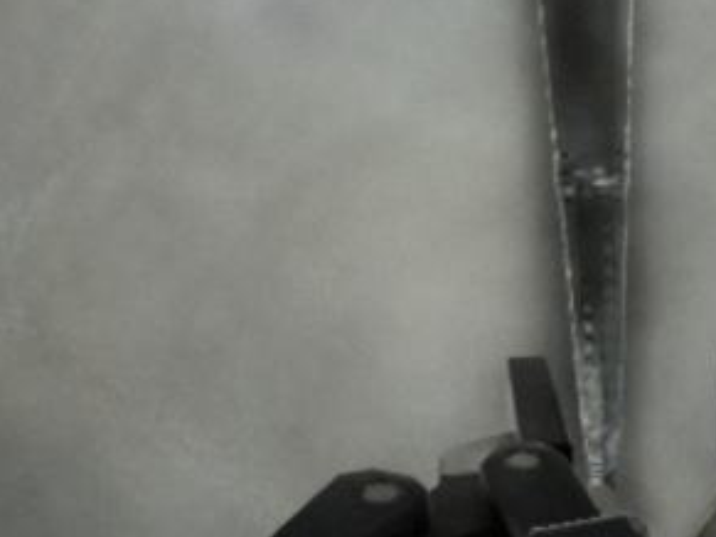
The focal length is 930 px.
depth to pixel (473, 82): 191 millimeters
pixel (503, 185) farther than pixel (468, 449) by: 62 millimeters
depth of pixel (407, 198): 199 millimeters
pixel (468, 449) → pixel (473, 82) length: 86 millimeters
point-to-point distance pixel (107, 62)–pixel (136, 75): 6 millimeters
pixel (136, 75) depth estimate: 193 millimeters
